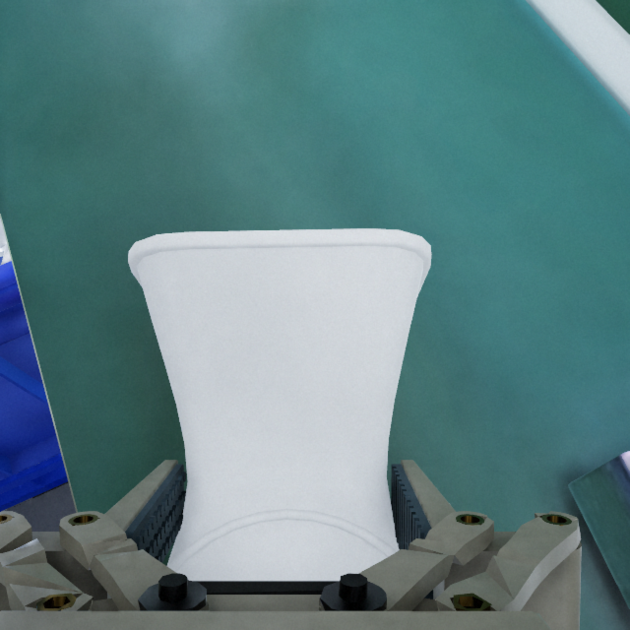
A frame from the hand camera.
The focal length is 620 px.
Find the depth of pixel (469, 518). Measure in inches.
5.2 inches from the camera.
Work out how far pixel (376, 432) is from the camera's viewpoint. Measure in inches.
Depth: 7.4 inches.
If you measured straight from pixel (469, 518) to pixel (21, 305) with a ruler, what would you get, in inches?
Approximately 18.5 inches.
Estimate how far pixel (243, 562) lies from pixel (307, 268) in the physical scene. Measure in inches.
Somewhere around 3.4 inches.
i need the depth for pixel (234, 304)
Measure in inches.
It's about 6.8 inches away.
